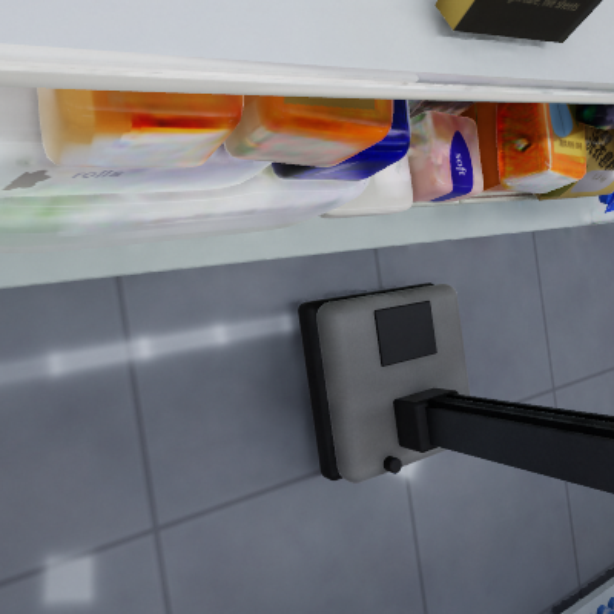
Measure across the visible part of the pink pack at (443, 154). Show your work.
Real size ≈ 16.6 cm
Endpoints: (438, 112), (449, 202)
Size in the image = √((449 − 438)² + (202 − 112)²) = 91 px
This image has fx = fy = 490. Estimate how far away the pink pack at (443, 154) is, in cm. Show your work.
Depth = focal length × real size ÷ size in the image = 490 × 16.6 ÷ 91 = 89.4 cm
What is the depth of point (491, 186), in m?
0.925
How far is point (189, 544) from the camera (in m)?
1.235
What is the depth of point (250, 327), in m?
1.339
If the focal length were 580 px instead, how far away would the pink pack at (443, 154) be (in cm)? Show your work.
Depth = focal length × real size ÷ size in the image = 580 × 16.6 ÷ 91 = 105.8 cm
